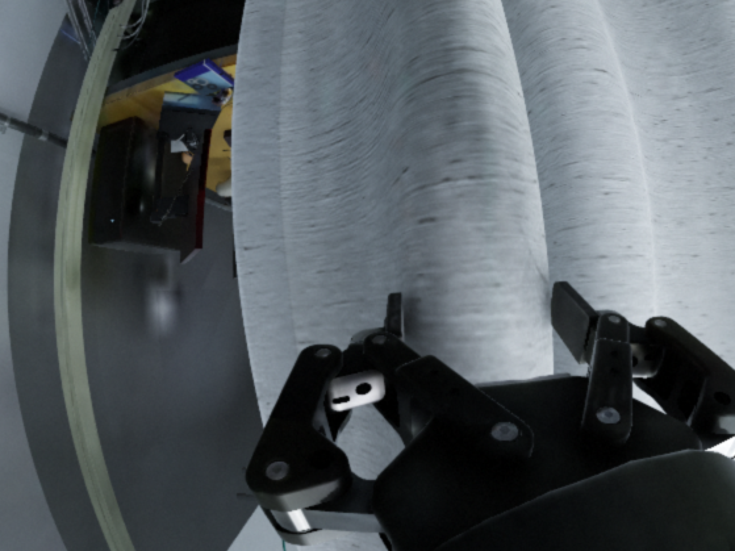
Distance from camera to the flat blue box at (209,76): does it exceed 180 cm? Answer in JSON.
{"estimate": false}
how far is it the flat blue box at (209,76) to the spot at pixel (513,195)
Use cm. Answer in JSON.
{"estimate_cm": 121}
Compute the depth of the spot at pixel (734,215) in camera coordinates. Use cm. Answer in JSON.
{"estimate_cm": 20}
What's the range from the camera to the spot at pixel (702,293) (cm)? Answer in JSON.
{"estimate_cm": 23}
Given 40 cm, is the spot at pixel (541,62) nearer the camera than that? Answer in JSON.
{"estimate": true}
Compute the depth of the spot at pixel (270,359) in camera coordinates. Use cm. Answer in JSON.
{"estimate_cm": 26}
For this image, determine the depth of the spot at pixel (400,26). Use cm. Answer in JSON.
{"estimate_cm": 15}
